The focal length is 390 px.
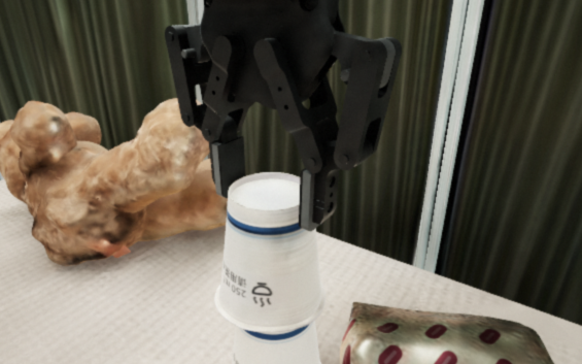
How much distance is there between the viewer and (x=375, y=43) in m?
0.16

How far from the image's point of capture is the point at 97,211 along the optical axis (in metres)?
0.41

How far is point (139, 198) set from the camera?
15.59 inches

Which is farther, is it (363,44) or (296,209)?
(296,209)

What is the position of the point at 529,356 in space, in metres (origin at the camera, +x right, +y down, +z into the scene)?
(0.167, 0.122, 0.271)

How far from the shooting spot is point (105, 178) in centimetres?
39.6

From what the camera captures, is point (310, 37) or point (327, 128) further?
point (327, 128)

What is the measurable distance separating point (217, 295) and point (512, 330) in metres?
0.22

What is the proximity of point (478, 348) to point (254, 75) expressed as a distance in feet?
0.79

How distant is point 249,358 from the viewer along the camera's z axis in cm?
26.7

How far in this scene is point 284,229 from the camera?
223 millimetres

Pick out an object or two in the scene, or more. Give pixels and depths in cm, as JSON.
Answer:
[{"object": "white cup", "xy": [288, 287], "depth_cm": 23.7}]

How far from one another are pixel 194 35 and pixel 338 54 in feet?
0.31

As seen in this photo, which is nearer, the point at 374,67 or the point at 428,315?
the point at 374,67

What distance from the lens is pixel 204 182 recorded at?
1.505 ft

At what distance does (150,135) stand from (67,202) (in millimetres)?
122

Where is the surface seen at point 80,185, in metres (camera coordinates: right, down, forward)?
(-0.224, 0.003, 0.410)

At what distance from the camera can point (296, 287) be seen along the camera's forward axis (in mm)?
239
